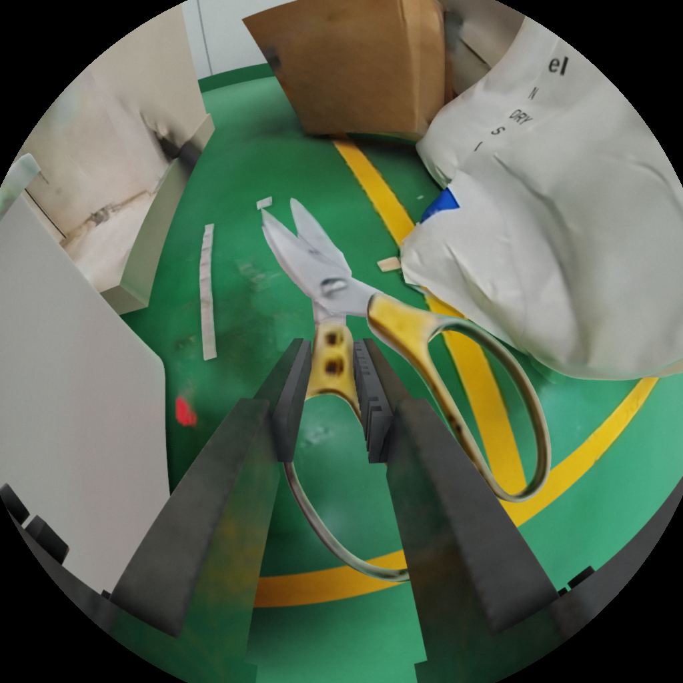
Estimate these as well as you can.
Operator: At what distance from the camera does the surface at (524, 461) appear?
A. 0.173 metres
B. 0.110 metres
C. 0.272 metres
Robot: C
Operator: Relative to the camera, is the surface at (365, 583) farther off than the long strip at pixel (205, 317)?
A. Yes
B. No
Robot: B
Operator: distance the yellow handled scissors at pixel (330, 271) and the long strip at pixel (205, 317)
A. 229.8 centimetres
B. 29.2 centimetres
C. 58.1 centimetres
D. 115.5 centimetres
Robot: B
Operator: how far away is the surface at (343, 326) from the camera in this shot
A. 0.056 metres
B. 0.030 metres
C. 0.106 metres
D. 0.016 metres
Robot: C
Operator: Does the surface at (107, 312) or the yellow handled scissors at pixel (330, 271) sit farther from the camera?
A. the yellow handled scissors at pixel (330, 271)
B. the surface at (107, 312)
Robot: B
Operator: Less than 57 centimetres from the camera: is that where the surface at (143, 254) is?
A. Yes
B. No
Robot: A
